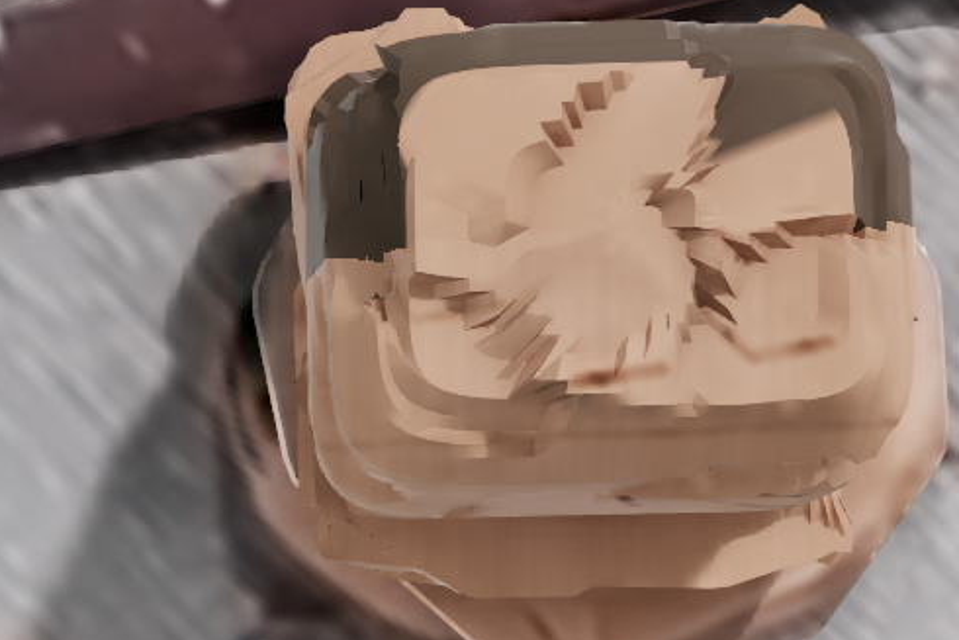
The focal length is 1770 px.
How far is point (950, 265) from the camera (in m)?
0.254
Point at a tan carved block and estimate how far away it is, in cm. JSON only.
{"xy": [599, 372], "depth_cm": 15.4}
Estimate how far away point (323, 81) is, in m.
0.221
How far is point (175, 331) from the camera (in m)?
0.255
